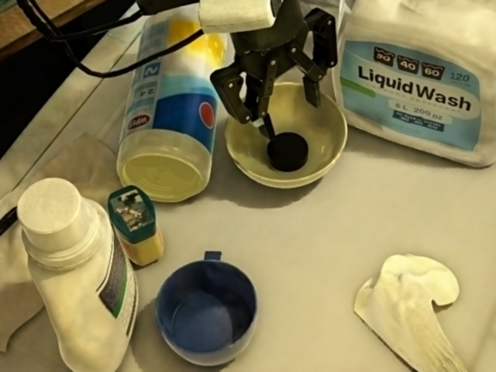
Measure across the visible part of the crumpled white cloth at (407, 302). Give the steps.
Actual size ≈ 11.9 cm
Opposite edges: (402, 255), (414, 368)
Size in pixels = √((414 - 402)² + (368 - 255)²) = 114 px
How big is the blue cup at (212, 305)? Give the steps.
Actual size ≈ 10.9 cm
Opposite edges: (171, 347), (245, 274)
Size in pixels = √((245 - 171)² + (347 - 274)²) = 104 px
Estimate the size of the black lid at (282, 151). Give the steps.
Actual size ≈ 4.8 cm
Opposite edges: (267, 151), (308, 151)
Size in pixels = 308 - 267 = 41 px
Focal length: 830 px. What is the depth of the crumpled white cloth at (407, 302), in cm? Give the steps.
Distance from the camera = focal length × actual size / size in pixels = 830 × 11.9 / 114 = 86.6 cm
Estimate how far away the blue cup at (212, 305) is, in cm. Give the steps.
Distance from the camera = focal length × actual size / size in pixels = 830 × 10.9 / 104 = 87.0 cm
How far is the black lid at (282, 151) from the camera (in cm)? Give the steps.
Distance from the camera = focal length × actual size / size in pixels = 830 × 4.8 / 41 = 97.2 cm
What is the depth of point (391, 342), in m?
0.853
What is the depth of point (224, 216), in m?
0.963
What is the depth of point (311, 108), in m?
1.000
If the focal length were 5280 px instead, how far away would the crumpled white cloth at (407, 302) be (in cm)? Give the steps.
Distance from the camera = focal length × actual size / size in pixels = 5280 × 11.9 / 114 = 551.2 cm
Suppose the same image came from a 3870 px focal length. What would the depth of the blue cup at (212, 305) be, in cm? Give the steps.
Distance from the camera = focal length × actual size / size in pixels = 3870 × 10.9 / 104 = 405.6 cm
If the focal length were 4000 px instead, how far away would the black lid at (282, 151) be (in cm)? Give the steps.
Distance from the camera = focal length × actual size / size in pixels = 4000 × 4.8 / 41 = 468.3 cm
